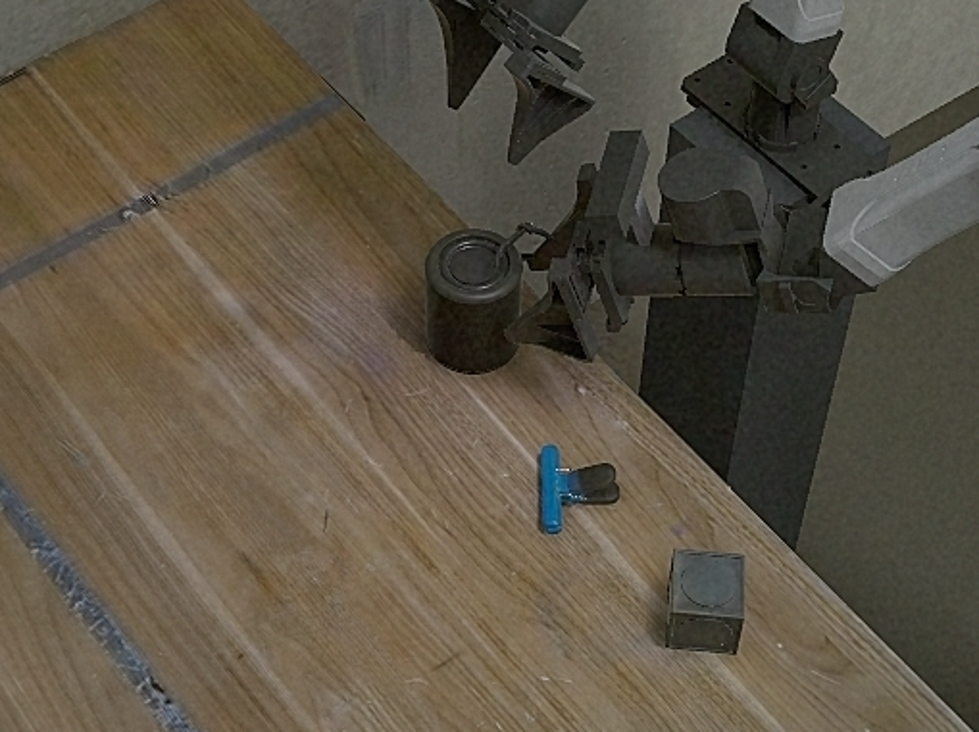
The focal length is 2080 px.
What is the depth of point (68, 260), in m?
1.87
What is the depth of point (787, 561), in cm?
161.7
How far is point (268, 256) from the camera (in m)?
1.85
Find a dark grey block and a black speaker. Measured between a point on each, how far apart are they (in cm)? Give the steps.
Dark grey block: pixel (706, 588), depth ≈ 154.6 cm
Black speaker: pixel (468, 317), depth ≈ 169.2 cm
Offset in the image plane ≈ 25.8 cm
Depth offset = 169.2 − 154.6 = 14.6 cm
Total distance = √(offset in the image plane² + depth offset²) = √(25.8² + 14.6²) = 29.6 cm
